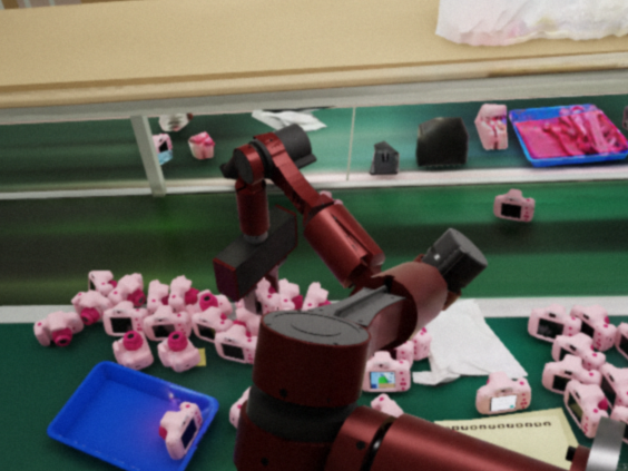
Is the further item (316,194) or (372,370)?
(372,370)

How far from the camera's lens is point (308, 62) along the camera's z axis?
1.104m

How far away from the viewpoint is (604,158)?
1.645 meters

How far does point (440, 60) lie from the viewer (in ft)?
3.478

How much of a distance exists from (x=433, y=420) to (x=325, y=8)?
0.777 meters

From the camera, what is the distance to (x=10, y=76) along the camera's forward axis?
46.68 inches

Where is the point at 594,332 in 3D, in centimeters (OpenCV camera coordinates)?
(47.6, 16.5, 116.0)

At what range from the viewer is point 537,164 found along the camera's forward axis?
1.648 metres

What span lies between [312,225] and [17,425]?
0.653 metres

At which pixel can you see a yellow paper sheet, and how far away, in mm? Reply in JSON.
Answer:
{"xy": [569, 438], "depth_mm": 1034}

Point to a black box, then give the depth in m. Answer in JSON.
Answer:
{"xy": [450, 140], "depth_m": 1.638}

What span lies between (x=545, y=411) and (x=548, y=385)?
0.152 ft

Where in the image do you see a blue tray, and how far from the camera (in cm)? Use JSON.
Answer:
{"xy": [127, 421], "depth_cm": 114.8}

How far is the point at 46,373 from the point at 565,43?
1.057 m

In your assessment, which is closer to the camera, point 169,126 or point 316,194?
point 316,194

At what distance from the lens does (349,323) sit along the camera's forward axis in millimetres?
534

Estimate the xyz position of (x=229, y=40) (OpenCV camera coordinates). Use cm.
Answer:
(-14.8, -34.4, 122.0)

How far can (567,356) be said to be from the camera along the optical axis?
3.574ft

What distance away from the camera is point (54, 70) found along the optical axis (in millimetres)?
1187

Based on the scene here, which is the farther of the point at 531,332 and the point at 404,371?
the point at 531,332
